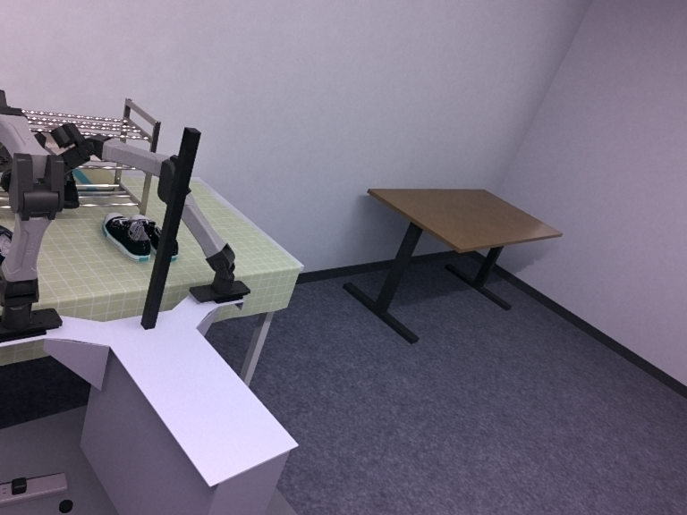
Roughly how far is the metal shoe rack seen at (47, 122) from the point at (127, 356) in the actual scene?
0.85 m

Roughly how far is the point at (256, 113) from the black canvas shoe seen at (112, 228) in the actual scene?
1.07 m

Roughly how far is the point at (298, 196) from the point at (224, 322) in the actual scene?
0.83 m

Roughly how far is the point at (176, 226) from the point at (306, 215) in the actual scene?
1.94 m

Determine whether the black canvas shoe seen at (112, 228) is located at a distance greater than 0.8 m from the camera.
yes

Need depth of the point at (106, 375) from the camera.
1.50 m

Give me the depth of the metal shoe rack seen at (47, 122).
1.74 m

Of the point at (224, 322) and the point at (127, 356), which sits deeper in the scene?
the point at (224, 322)

